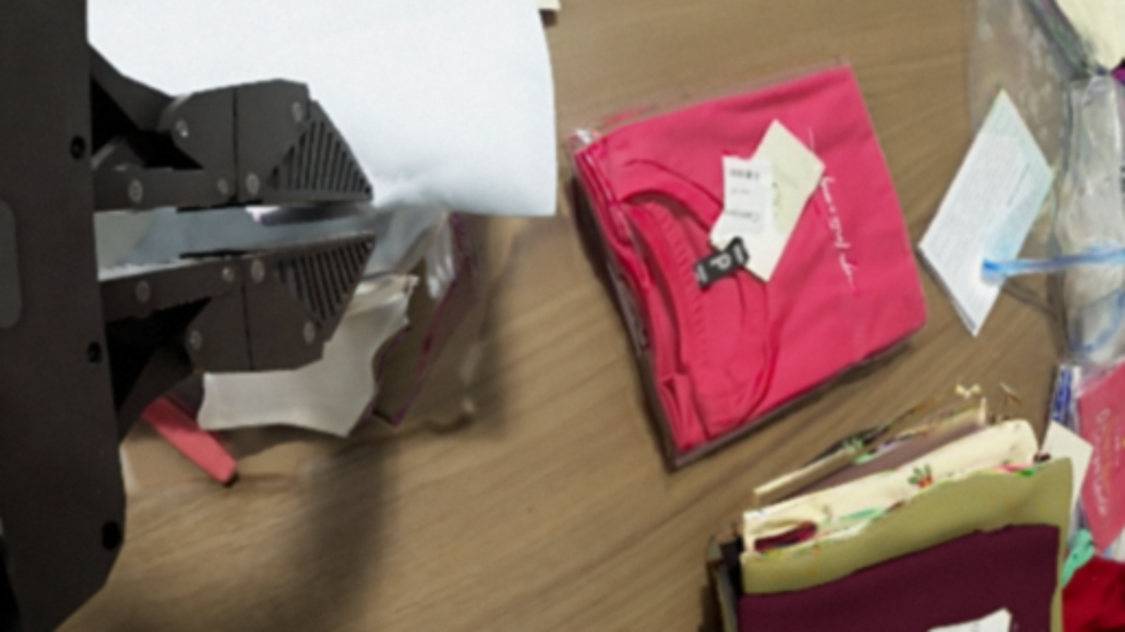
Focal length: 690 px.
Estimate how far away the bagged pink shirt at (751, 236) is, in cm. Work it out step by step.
Real span ≈ 19.7 cm
Edge pixels: (701, 94), (808, 394)
Span in pixels = √((808 - 701)² + (394 - 94)²) = 319 px
Depth = focal length · real span / span in pixels = 690 · 19.7 / 319 = 42.6 cm
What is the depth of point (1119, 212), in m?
0.53
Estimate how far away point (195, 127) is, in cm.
10.8
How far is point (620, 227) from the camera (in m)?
0.37
